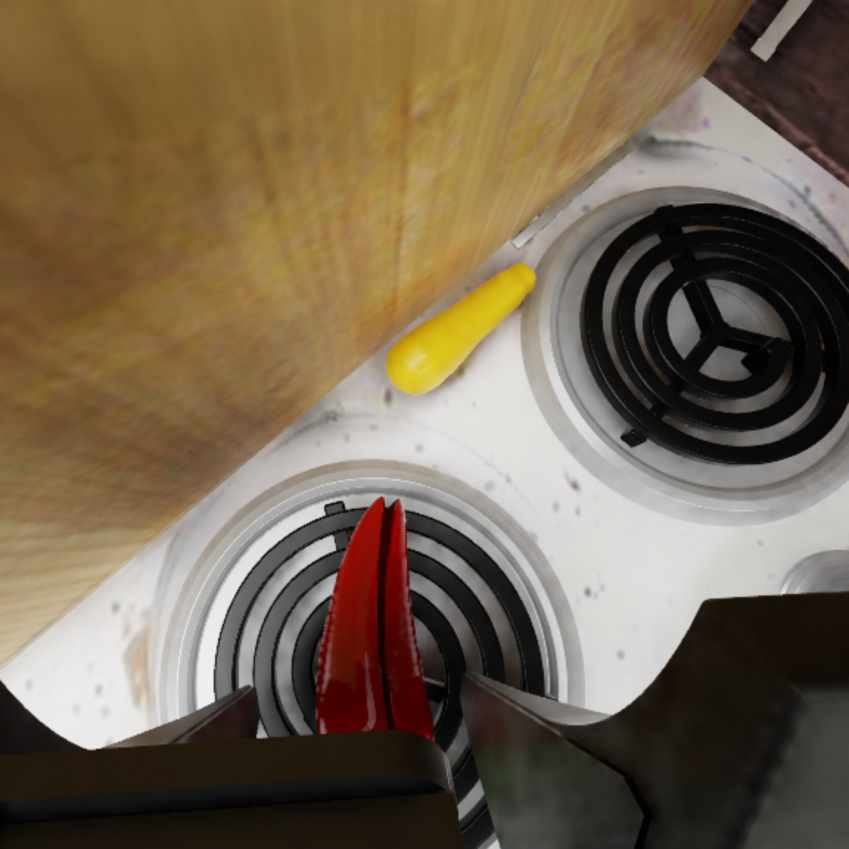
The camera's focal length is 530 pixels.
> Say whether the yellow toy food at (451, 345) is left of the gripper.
no
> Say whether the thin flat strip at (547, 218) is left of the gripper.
no
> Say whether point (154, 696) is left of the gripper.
yes
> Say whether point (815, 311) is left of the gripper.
no
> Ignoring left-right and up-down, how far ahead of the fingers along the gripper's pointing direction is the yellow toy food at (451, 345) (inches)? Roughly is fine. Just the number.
3
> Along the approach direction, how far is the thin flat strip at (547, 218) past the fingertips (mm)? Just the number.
125
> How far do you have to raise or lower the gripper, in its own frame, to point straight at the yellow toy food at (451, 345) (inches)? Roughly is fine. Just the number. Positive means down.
-3
